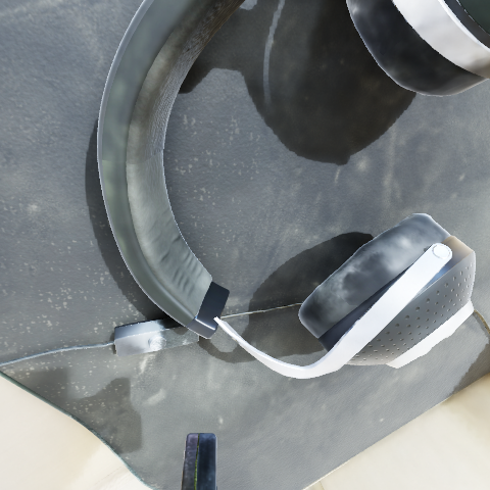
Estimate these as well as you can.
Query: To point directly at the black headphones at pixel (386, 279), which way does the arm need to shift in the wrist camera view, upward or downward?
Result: The gripper should go up.
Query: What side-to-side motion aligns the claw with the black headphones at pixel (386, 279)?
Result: I'd say 92 mm to the right.
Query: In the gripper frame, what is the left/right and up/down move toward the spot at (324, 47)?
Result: Shift 66 mm to the right and 175 mm up.
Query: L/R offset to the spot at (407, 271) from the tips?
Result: About 102 mm to the right.
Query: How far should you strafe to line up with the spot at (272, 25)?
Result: Looks like 35 mm to the right.
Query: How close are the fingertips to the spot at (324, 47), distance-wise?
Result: Close to 208 mm.
